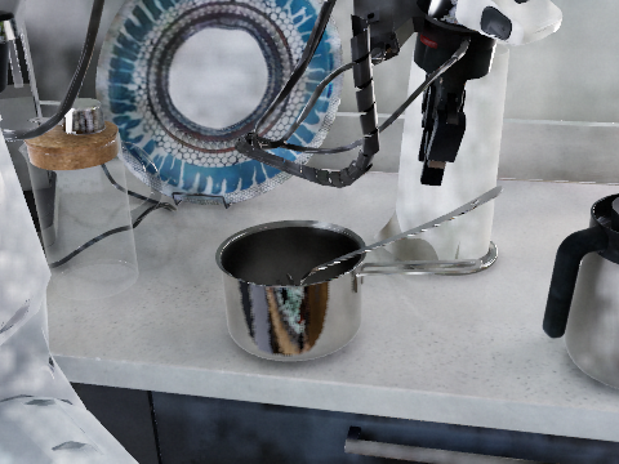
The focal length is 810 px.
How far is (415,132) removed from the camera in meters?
1.024

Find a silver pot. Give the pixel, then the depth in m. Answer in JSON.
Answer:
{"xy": [257, 324], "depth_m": 0.885}

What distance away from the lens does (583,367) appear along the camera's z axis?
0.851m

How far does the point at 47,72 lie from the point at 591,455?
3.827 ft

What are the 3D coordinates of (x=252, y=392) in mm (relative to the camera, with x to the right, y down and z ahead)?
(-63, 178, 902)

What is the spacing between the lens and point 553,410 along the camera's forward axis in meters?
0.820

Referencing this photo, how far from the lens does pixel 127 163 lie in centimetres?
136.6

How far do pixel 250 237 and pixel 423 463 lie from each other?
1.089ft

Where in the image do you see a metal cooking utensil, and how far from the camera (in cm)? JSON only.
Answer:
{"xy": [494, 193], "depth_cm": 84.8}

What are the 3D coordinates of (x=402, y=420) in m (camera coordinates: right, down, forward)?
(0.103, 0.209, 0.895)

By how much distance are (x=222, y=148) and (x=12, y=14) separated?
1.287 feet

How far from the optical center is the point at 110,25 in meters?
1.461

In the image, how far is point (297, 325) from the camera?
87.5 centimetres

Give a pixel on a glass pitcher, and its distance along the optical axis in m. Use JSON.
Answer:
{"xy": [71, 188], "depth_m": 0.987}

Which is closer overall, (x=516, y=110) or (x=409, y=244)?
(x=409, y=244)

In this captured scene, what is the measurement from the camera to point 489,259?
3.590 ft

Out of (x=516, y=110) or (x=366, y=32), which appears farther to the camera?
(x=516, y=110)

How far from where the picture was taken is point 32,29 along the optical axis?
1.499 m

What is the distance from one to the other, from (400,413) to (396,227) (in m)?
0.309

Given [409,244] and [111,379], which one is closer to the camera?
[111,379]
